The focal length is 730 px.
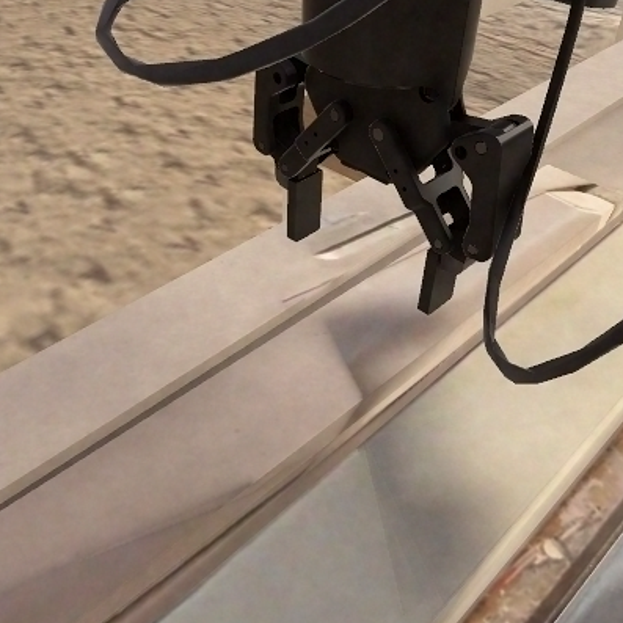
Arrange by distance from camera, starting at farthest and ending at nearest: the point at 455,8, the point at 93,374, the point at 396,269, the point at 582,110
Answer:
the point at 582,110, the point at 396,269, the point at 93,374, the point at 455,8

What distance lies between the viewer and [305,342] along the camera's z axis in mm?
424

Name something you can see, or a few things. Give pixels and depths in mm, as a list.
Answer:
- board [195, 487]: 344 mm

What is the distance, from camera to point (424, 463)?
0.363 m

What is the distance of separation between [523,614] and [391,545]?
0.083 meters

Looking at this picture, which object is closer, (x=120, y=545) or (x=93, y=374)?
(x=120, y=545)

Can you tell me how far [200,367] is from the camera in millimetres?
421

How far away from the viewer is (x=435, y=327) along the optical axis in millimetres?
438

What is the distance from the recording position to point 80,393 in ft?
1.310

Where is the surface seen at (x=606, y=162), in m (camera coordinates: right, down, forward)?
(0.257, -0.130, 0.639)

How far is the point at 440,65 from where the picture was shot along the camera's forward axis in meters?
0.294

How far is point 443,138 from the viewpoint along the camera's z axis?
0.312m

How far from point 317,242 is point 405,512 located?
0.759ft

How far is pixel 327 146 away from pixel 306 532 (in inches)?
7.41

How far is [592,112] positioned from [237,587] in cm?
58.0

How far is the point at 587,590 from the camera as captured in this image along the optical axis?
0.357 metres

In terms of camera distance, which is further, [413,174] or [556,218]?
[556,218]

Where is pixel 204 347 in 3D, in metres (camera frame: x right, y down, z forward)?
(-0.063, 0.021, 0.430)
